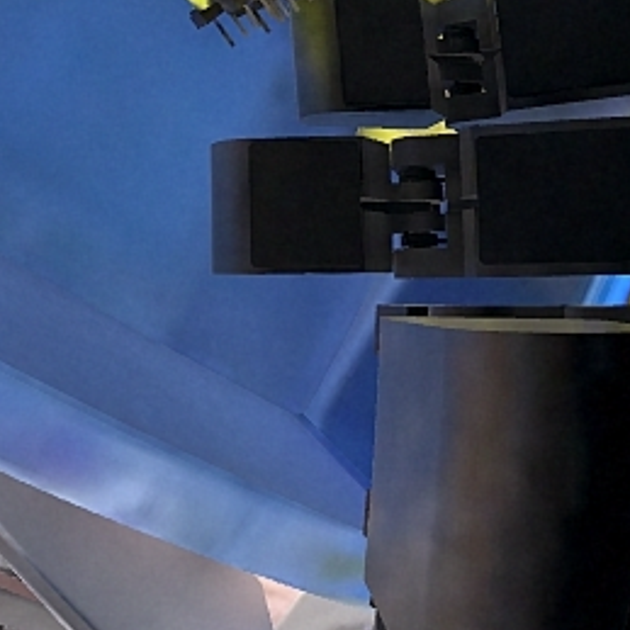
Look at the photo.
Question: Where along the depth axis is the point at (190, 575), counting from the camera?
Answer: 21.8 centimetres or so.

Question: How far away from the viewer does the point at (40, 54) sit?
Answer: Looks like 18.7 centimetres.

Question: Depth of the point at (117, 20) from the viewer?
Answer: That's 19.7 centimetres.

